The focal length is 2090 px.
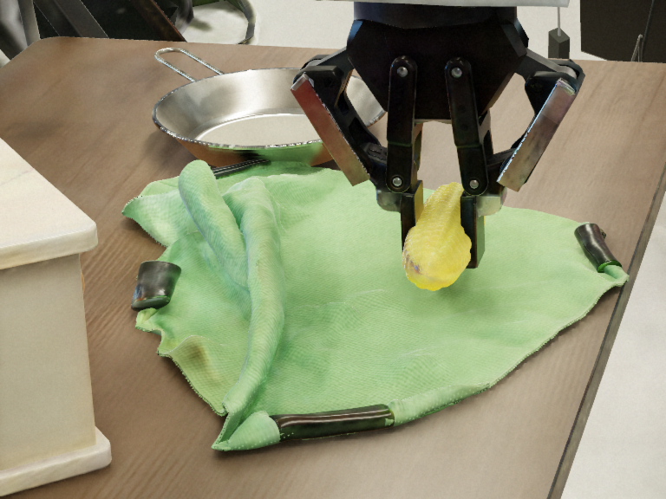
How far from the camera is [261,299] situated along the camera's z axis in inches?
37.29

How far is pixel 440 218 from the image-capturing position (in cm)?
99.1

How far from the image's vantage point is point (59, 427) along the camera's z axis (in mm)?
862

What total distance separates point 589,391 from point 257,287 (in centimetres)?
15.8

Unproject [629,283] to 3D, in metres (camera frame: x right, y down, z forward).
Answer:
(0.147, 0.017, 1.036)

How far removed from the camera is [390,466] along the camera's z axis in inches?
34.07

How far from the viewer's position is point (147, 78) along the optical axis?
4.408 ft

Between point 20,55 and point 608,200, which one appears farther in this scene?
point 20,55

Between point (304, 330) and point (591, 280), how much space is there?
0.143 metres

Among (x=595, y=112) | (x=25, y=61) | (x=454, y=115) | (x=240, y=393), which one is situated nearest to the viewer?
(x=240, y=393)

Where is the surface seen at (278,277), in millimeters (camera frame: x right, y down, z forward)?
(-25, 13, 978)

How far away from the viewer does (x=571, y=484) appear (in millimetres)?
2248

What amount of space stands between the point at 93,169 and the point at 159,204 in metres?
0.109

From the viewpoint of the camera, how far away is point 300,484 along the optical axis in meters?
0.855

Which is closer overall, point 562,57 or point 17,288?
point 17,288

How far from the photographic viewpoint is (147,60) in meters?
1.378

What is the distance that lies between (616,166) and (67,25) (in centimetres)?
44.6
